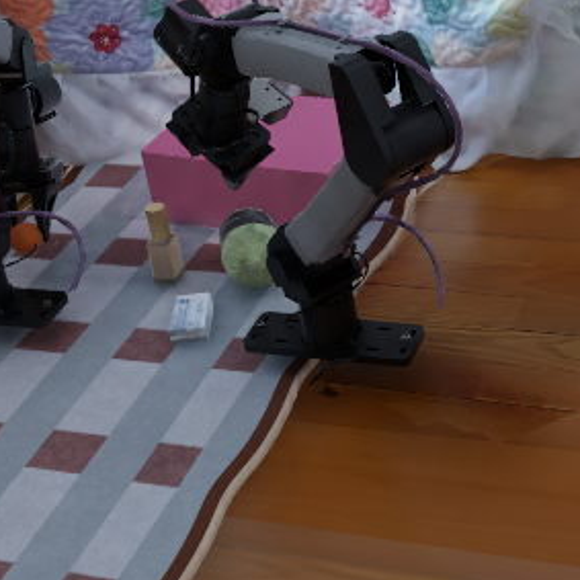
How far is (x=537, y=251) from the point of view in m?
1.89

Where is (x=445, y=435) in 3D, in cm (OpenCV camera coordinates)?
(16.3, 15.1, 160.0)

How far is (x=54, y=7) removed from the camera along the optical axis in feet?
7.24

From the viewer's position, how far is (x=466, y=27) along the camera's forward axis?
6.400ft

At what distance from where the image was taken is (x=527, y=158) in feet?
6.89

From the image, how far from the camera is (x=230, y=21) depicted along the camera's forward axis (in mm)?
1535

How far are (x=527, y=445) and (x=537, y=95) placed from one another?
604 millimetres

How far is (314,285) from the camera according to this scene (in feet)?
5.47

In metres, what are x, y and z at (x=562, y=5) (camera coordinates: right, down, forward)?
(0.345, -0.360, 1.895)

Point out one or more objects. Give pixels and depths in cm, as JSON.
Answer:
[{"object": "white tissue pack", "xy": [181, 328], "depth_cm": 180.5}]

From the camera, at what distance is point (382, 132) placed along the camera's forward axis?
139.8 centimetres

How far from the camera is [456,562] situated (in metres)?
1.43
